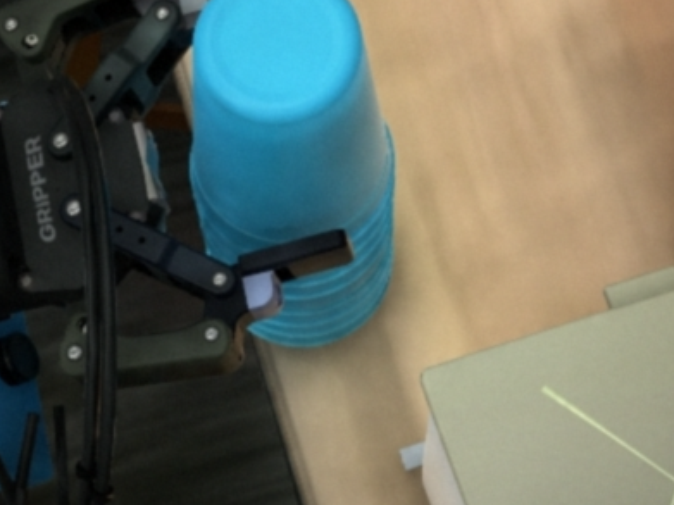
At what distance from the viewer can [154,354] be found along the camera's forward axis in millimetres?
750

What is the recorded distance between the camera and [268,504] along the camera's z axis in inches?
75.97

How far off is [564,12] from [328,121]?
27.5cm

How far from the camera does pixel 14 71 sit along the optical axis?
2044 millimetres

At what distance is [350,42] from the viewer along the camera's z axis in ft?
2.30

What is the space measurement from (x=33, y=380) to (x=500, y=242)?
203 millimetres

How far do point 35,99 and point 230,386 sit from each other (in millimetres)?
1187

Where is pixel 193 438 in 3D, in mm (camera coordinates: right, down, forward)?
(-125, 163, 1947)

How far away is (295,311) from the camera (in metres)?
0.86

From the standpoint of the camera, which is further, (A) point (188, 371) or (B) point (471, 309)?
(B) point (471, 309)

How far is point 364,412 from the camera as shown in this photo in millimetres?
906

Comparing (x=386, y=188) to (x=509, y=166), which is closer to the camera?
(x=386, y=188)

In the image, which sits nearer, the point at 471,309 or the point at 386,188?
the point at 386,188

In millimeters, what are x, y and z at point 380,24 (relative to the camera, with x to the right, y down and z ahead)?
(19, -98, 956)

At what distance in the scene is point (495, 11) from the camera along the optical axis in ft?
3.14

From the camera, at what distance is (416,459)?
89.7 cm

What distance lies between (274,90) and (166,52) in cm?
11.6
